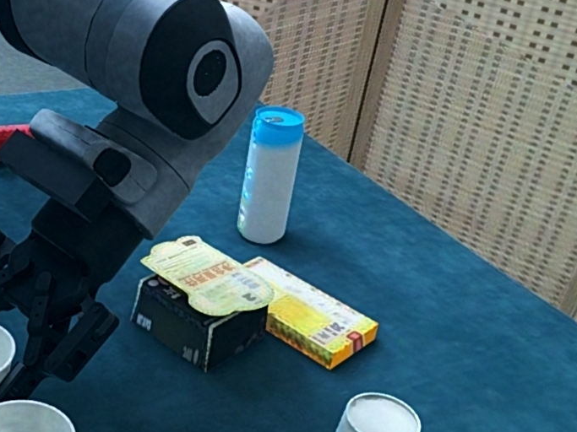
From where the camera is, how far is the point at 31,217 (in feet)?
2.938

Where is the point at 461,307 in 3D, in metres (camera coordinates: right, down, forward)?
(0.180, 0.097, 0.880)

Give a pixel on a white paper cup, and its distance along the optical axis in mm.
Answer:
(388,427), 578 mm

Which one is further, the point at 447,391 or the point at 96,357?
the point at 447,391

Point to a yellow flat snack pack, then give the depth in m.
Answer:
[220, 288], 0.724 m

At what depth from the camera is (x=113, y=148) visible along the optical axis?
55.4cm

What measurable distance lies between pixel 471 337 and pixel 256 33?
39.1 cm

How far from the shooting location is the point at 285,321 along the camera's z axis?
2.526 ft

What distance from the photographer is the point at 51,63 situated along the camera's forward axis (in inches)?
22.73

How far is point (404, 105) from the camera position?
5.067 feet

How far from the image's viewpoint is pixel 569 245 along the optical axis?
143.5 cm

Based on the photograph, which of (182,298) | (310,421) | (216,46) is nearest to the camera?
(216,46)

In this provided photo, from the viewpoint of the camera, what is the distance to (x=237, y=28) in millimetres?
598

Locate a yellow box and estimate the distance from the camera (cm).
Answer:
(345,334), 76.7 cm

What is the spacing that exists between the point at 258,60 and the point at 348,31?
3.105 feet

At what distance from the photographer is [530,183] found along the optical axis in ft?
4.737

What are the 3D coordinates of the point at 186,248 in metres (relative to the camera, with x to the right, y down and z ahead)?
(-0.097, 0.031, 0.774)

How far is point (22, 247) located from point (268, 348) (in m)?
0.257

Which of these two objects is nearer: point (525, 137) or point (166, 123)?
point (166, 123)

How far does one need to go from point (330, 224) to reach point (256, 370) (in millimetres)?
306
